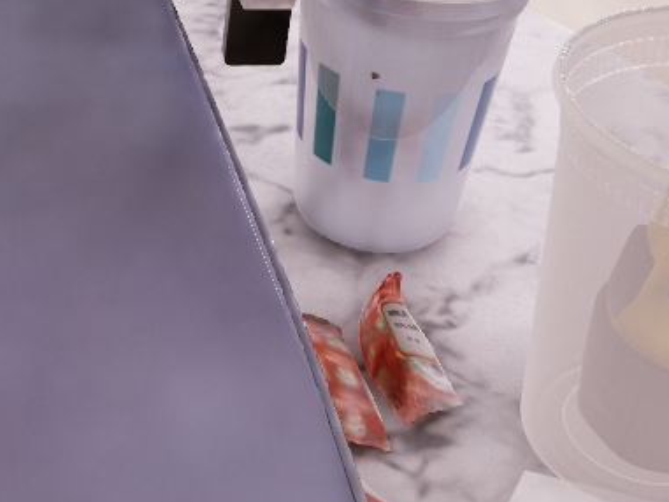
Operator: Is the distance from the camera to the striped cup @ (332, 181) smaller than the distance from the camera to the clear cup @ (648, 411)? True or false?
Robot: False
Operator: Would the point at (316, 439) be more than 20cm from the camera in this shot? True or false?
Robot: True
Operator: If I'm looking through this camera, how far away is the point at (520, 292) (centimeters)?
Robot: 64.7cm
